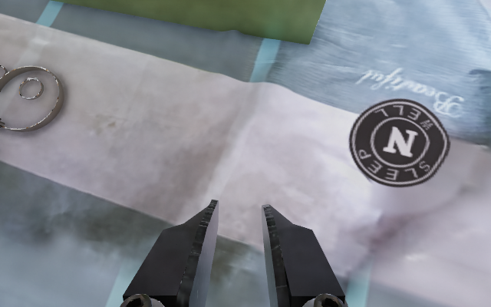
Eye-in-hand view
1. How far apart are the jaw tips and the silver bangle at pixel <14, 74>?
The distance separating the silver bangle at pixel <14, 74> from the fingertips is 25 centimetres.
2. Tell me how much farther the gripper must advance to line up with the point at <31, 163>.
The fingertips would draw even with the point at <31, 163> after a forward move of 9 centimetres.
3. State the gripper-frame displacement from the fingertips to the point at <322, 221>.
In the tool frame, the point at <322, 221> is offset from the fingertips by 6 centimetres to the right, 4 centimetres down and 7 centimetres forward.
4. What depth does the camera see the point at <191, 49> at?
The distance from the camera to the point at <191, 49> is 23 centimetres.
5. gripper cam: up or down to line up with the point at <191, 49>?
To point straight at the point at <191, 49>, the robot's hand shifts in its camera picture up.
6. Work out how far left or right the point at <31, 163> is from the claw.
The left/right gap between the gripper fingers and the point at <31, 163> measures 17 centimetres to the left.
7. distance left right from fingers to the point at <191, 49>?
Centering the tool tip on the point at <191, 49> calls for a sideways translation of 5 centimetres to the left.
